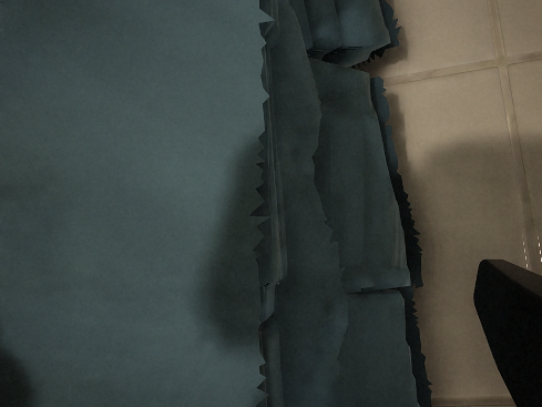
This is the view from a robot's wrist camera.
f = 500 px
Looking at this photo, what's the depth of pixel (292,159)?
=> Around 10.1 cm.
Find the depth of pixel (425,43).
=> About 17.9 cm from the camera.
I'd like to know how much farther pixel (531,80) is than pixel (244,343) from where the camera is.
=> That's about 10.1 cm.
